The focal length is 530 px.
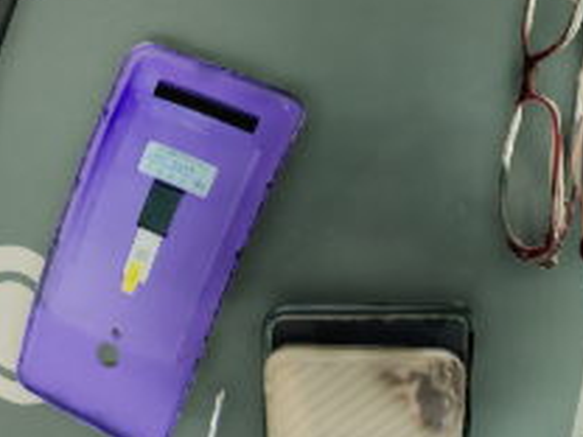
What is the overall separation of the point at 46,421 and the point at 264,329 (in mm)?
114

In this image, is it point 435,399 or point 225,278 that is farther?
point 225,278

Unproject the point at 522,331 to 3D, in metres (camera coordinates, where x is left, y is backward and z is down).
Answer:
(-0.086, -0.180, 0.040)

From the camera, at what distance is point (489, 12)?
18.1 centimetres

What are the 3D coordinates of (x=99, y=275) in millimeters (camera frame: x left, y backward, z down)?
(75, -197, 20)

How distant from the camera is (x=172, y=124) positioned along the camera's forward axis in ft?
0.634

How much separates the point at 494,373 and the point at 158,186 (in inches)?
5.70

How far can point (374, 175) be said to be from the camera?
187 mm

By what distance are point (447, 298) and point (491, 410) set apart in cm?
4.8

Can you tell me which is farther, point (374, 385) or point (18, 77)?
point (18, 77)

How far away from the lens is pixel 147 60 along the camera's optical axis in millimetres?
192

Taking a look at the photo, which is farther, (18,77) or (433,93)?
(18,77)

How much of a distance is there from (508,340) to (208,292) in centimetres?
11.3

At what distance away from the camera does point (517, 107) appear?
0.572 feet

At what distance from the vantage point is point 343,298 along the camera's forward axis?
0.618 feet

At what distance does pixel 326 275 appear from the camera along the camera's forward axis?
18.9 centimetres

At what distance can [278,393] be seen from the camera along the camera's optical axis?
0.563ft
